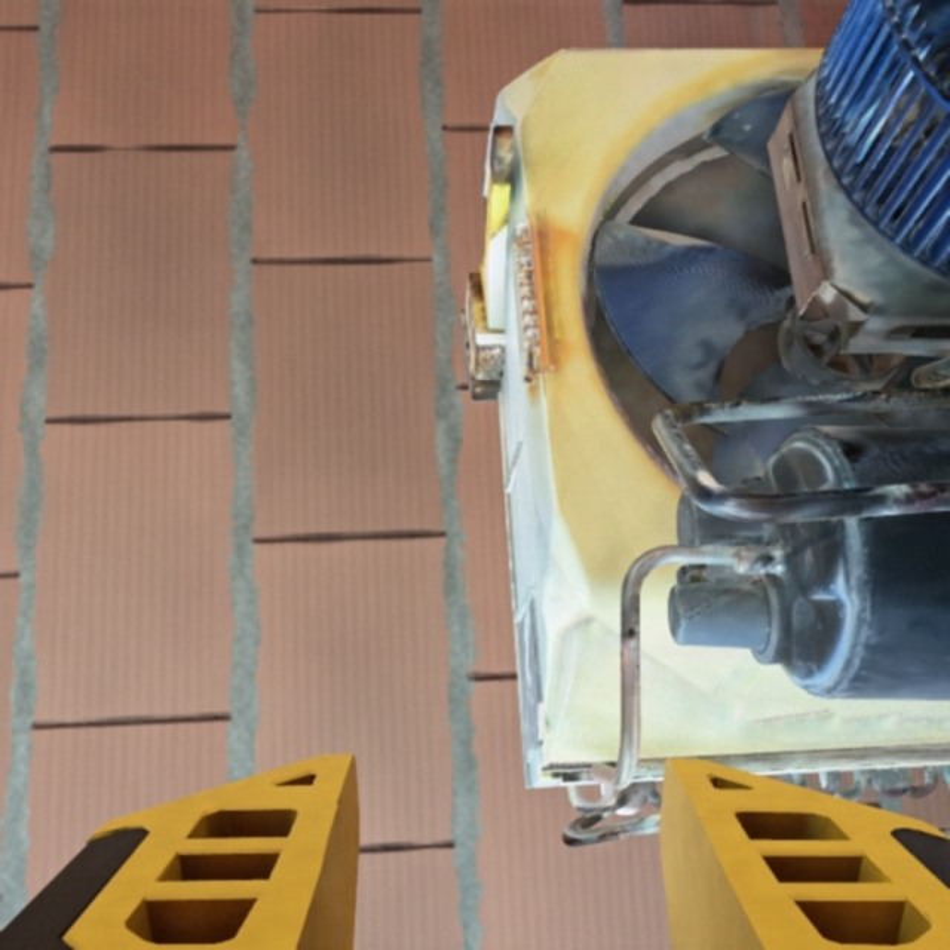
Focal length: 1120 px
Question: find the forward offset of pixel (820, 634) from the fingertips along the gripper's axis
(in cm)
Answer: 26 cm

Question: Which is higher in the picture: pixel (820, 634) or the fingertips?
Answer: pixel (820, 634)

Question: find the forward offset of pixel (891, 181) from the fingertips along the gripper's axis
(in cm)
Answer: 35 cm

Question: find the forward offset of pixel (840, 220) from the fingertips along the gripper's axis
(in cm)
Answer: 39 cm

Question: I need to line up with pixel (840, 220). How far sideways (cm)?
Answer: right 16 cm

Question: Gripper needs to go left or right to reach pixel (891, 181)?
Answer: right

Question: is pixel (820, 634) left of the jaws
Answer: no

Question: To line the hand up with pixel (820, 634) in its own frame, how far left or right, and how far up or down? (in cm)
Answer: right 13 cm, then down 13 cm

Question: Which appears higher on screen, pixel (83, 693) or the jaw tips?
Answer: pixel (83, 693)

